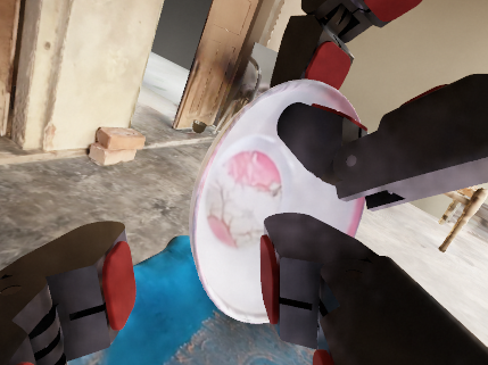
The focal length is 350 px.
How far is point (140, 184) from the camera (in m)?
1.716
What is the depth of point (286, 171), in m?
0.279
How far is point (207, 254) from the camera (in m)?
0.226
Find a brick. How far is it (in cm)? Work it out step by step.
Position in the image: (123, 134)
Opposite edges: (96, 137), (145, 139)
Apparent span = sqrt((145 - 96)^2 + (139 - 137)^2) = 49 px
Real span: about 24.8 cm
Distance = focal length * real span / apparent span = 350 * 24.8 / 49 = 177.1 cm
